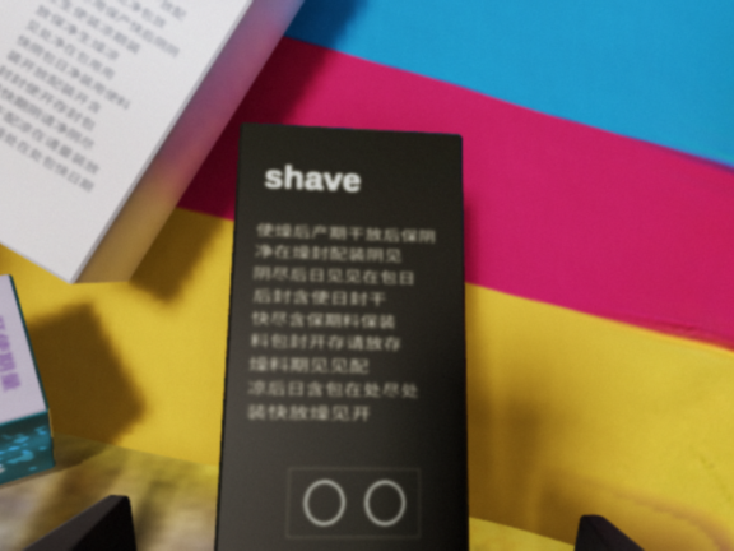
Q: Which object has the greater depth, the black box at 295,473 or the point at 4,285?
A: point at 4,285
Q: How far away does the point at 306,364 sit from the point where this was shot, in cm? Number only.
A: 11.3
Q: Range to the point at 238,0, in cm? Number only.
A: 12.2
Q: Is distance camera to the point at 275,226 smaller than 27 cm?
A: yes
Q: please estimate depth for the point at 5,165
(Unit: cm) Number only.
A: 12.0
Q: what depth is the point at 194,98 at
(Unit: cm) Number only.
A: 12.4
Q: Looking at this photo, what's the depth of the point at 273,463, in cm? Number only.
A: 10.9
